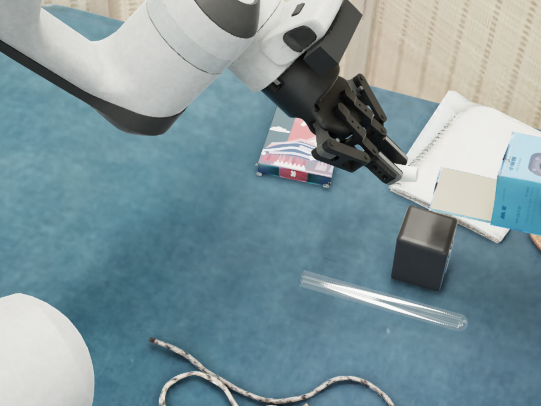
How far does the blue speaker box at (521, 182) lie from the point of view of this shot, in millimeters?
990
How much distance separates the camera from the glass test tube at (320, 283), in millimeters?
1124
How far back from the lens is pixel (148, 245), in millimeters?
1178
